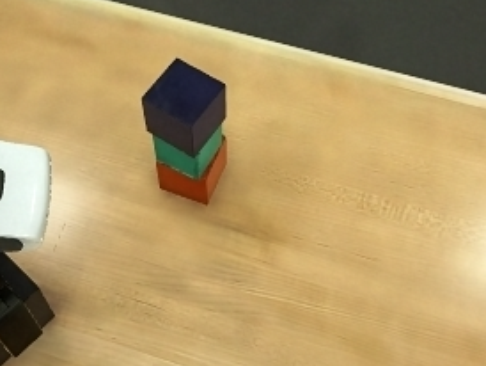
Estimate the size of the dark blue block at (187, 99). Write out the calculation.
Real size ≈ 6.9 cm
Edge pixels: (163, 141), (204, 72)
Size in pixels = √((204 − 163)² + (141 − 72)²) = 80 px
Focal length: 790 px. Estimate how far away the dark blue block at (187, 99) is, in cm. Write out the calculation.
Distance from the camera = focal length × real size ÷ size in pixels = 790 × 6.9 ÷ 80 = 68.1 cm
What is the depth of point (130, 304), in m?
0.69
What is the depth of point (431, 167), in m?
0.76
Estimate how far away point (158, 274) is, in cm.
70.9
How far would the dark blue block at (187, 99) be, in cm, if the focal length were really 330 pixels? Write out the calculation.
Distance from the camera = focal length × real size ÷ size in pixels = 330 × 6.9 ÷ 80 = 28.5 cm
